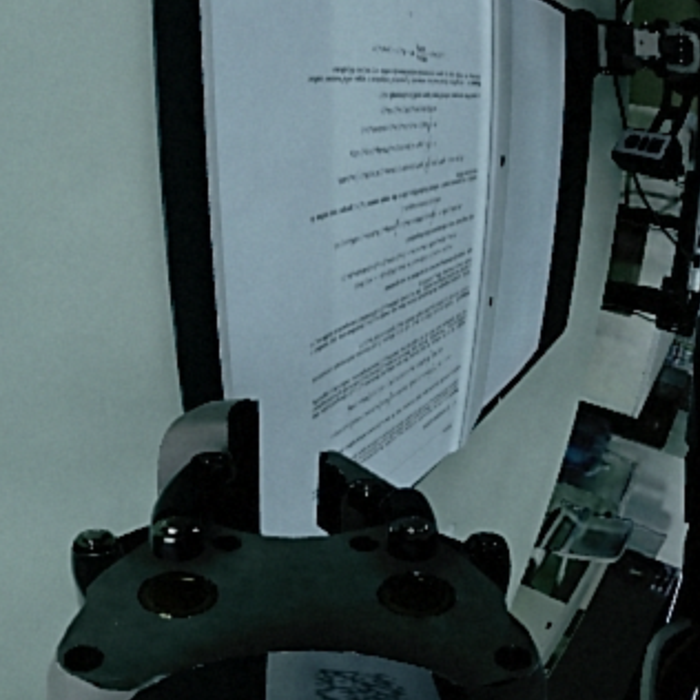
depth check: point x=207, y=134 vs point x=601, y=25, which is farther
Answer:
point x=601, y=25
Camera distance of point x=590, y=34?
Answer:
about 409 mm
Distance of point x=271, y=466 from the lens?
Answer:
about 226 mm
